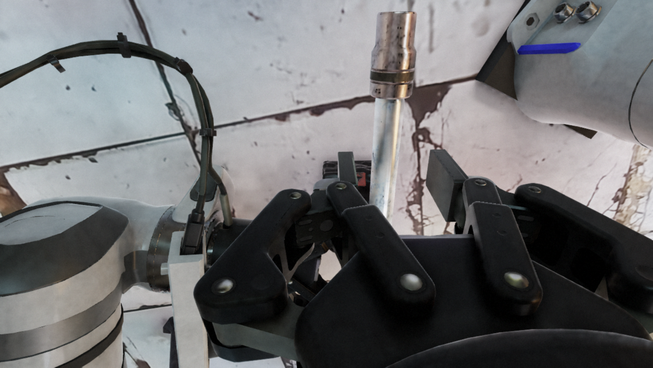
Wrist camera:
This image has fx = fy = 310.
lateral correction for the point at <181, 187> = left
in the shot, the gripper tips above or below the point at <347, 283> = above
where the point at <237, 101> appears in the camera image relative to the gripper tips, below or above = above
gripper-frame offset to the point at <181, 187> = left: 248 millimetres, then down: 148 millimetres, then forward: 232 millimetres
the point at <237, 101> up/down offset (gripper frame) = down: 24 millimetres
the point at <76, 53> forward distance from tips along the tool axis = 95 millimetres
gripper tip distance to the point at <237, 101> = 281 millimetres
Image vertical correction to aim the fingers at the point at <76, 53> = up
